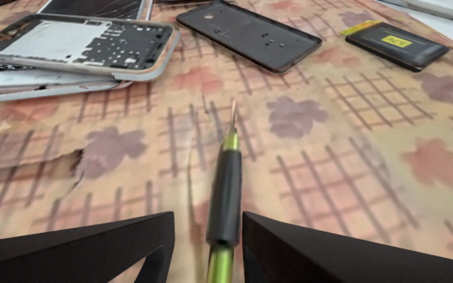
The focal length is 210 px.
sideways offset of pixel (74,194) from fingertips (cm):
left by 6.6
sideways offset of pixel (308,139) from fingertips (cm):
right by 5.4
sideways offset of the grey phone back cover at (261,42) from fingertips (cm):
right by 3.8
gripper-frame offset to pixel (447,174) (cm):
right by 11.8 / up by 1.6 / forward by 2.1
